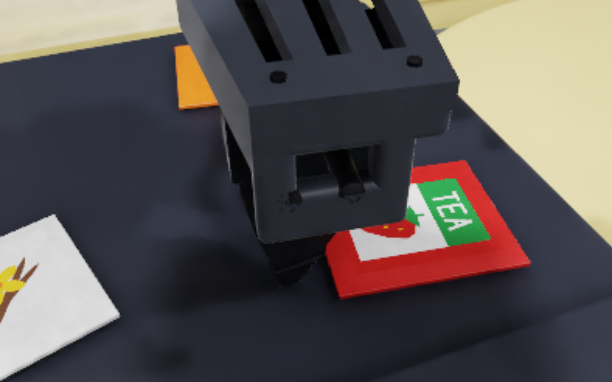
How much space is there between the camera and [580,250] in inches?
9.66

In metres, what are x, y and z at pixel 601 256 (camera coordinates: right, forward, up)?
(0.116, 0.243, -0.026)

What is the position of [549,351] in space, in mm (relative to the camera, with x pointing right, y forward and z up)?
(78, 199, -52)

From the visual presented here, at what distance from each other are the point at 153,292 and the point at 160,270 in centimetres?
1.1

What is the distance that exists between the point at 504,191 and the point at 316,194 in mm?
162

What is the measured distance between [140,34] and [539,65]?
1.876 ft

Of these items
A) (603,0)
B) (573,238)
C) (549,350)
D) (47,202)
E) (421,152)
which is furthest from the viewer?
(603,0)

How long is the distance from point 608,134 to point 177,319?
650 mm

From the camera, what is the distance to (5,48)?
88.7cm

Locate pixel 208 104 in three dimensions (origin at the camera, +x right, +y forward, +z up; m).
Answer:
(-0.050, 0.321, 0.044)

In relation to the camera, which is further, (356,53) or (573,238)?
(573,238)

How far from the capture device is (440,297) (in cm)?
22.9

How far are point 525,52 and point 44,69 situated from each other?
701mm

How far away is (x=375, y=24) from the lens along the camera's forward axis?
0.16 metres

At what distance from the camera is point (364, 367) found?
20.8 centimetres

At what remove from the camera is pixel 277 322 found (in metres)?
0.22

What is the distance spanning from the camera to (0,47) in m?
0.89

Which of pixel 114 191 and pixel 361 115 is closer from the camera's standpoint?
pixel 361 115

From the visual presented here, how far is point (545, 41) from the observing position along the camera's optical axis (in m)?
0.89

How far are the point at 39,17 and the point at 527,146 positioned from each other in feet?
2.42

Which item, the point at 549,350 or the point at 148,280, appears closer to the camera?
the point at 549,350

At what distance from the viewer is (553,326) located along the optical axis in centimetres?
20.7

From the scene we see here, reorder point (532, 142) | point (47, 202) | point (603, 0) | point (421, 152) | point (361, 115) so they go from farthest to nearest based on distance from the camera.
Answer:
point (603, 0) > point (532, 142) > point (421, 152) > point (47, 202) > point (361, 115)
